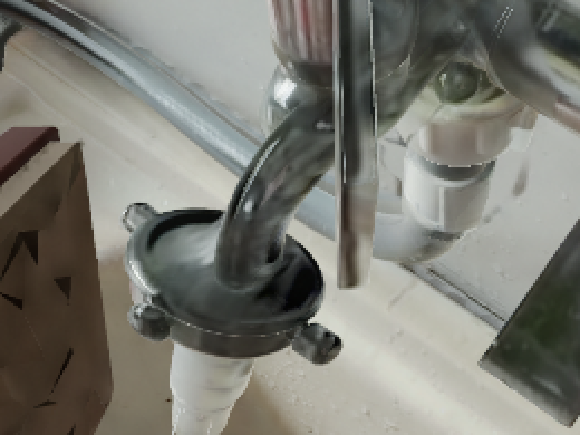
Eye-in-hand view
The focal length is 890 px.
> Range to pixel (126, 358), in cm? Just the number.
46.9
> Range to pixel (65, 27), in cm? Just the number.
41.3
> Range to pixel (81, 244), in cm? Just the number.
6.8
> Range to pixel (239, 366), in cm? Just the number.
16.0
